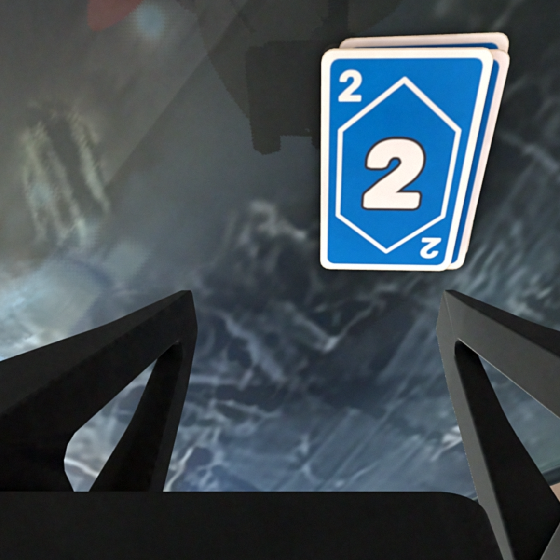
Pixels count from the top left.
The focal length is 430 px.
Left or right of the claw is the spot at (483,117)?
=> right
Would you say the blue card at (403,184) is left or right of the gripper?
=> right
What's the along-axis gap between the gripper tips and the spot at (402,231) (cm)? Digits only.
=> 6.3
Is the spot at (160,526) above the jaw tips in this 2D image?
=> no
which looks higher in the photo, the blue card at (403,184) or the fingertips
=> the blue card at (403,184)
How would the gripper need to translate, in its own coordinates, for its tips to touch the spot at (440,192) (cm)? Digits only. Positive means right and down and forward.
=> [4.9, -1.2, 6.1]
